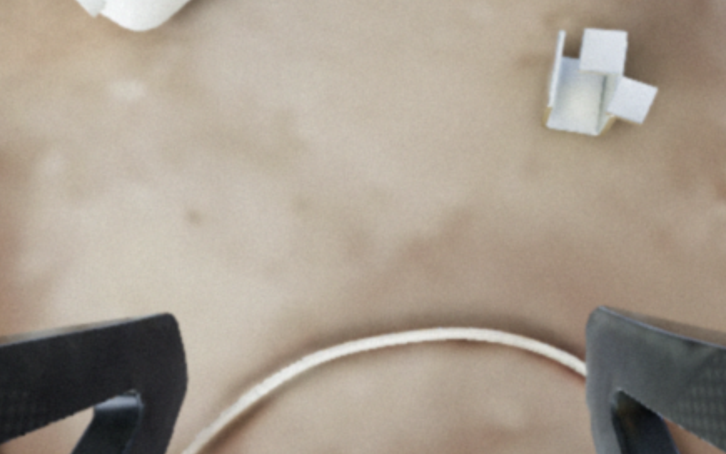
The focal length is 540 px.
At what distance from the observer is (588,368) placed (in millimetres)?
83

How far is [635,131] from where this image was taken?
0.690ft

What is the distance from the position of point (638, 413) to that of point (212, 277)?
177mm

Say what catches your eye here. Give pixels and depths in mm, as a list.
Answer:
- small silver metal bracket (586,92): 214 mm
- white power cord (319,356): 194 mm

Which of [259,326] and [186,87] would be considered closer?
[259,326]

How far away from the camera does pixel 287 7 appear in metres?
0.248

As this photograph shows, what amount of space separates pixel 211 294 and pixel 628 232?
164 millimetres

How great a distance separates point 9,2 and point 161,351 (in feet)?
0.816

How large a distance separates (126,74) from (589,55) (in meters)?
0.190

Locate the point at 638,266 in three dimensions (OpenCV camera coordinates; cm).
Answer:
(10.6, 1.5, 19.5)

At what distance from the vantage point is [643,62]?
0.716 ft

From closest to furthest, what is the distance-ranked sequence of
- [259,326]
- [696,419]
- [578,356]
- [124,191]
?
[696,419]
[578,356]
[259,326]
[124,191]

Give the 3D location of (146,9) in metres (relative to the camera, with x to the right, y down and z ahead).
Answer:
(-0.081, -0.081, 0.226)

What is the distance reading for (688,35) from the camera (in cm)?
21.9

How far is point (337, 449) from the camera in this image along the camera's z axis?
19.1cm

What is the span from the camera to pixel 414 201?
8.45 inches

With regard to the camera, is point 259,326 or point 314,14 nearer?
point 259,326

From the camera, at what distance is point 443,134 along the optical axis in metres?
0.221
